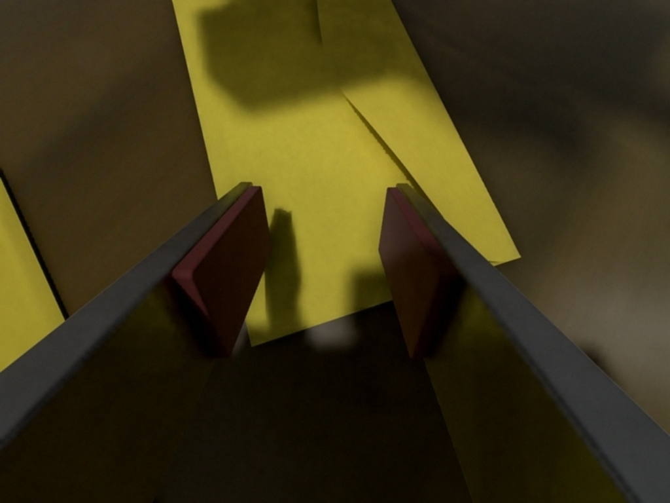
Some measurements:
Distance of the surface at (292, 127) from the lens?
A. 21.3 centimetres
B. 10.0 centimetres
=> B. 10.0 centimetres
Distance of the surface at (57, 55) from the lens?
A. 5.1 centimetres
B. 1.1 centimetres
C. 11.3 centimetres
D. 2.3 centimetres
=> C. 11.3 centimetres
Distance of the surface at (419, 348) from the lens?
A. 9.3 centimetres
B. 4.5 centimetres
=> B. 4.5 centimetres
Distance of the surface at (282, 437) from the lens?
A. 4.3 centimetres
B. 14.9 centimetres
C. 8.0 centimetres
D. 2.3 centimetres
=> C. 8.0 centimetres
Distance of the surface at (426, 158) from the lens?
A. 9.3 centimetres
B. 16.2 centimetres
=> A. 9.3 centimetres
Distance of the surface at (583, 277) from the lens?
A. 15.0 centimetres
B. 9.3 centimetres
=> B. 9.3 centimetres
